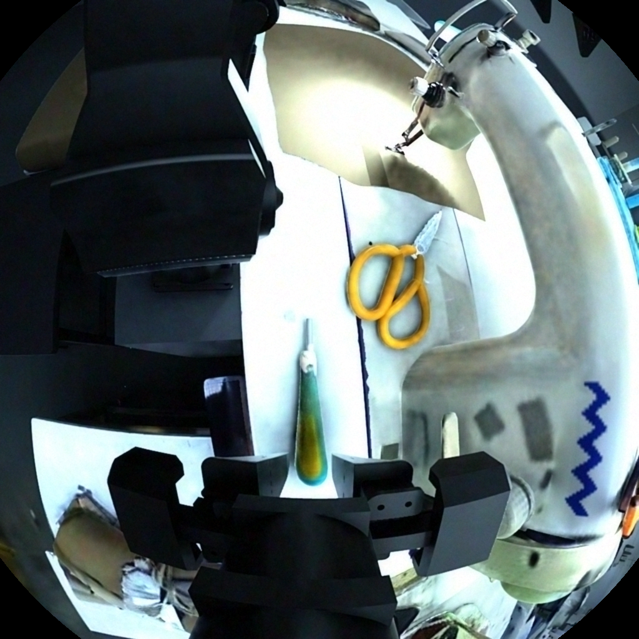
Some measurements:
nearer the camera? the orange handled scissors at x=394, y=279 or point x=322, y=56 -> the orange handled scissors at x=394, y=279
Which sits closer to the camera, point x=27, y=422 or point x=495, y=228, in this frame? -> point x=495, y=228
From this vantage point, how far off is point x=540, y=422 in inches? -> 4.8 inches
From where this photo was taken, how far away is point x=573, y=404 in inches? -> 4.1 inches
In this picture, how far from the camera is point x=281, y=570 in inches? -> 1.9 inches
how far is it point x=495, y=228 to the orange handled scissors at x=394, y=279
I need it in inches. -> 10.4 inches
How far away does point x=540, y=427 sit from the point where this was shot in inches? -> 4.8 inches
